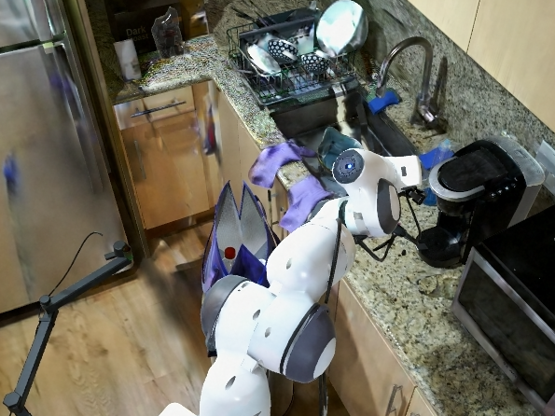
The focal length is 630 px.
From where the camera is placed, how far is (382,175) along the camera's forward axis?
123.9cm

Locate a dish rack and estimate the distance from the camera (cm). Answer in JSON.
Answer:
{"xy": [261, 83], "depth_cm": 232.0}

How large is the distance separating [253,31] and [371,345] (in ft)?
3.816

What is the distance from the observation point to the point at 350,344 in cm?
199.0

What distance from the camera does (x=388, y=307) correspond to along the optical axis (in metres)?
1.656

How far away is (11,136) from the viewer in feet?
6.878

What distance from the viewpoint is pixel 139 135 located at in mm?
2474

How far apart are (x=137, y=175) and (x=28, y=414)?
1.446 metres

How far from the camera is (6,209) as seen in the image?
89.73 inches

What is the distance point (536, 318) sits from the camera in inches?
50.97

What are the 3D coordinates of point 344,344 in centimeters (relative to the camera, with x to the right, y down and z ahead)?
(22.1, 44.8, 204.2)

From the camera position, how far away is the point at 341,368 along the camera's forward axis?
7.074 ft

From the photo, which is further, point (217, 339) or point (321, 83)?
point (321, 83)

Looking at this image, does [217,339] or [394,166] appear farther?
[394,166]

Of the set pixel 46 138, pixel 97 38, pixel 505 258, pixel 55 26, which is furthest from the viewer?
pixel 97 38

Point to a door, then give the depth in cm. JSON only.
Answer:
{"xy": [159, 159], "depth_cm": 259.3}

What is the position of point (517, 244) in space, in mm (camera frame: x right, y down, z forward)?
(554, 85, 1421)

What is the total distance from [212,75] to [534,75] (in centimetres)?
137.2

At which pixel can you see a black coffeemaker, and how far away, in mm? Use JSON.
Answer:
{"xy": [468, 199], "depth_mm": 1534}

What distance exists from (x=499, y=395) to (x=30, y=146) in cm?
164.2
